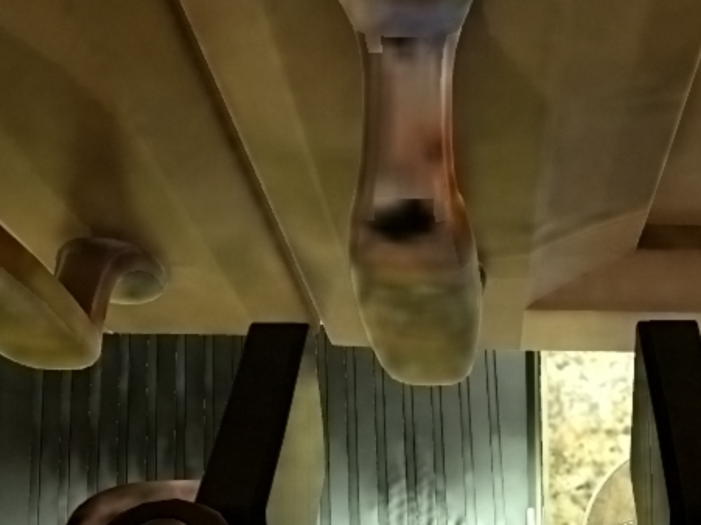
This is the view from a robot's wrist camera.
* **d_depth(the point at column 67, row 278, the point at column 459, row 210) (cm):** 7.2
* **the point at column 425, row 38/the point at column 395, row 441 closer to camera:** point at column 425, row 38
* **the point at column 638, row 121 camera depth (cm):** 16.3
